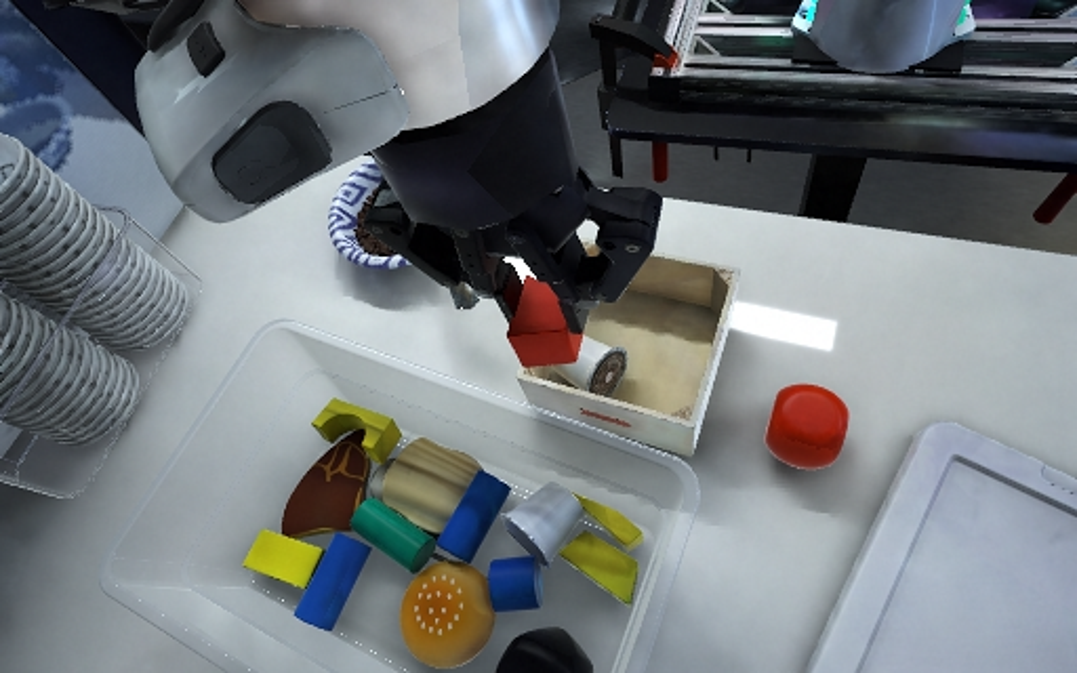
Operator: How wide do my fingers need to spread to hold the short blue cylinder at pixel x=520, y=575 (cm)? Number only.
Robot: 3.7
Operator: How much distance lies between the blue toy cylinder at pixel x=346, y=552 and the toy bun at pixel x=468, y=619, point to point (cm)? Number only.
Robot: 10.2
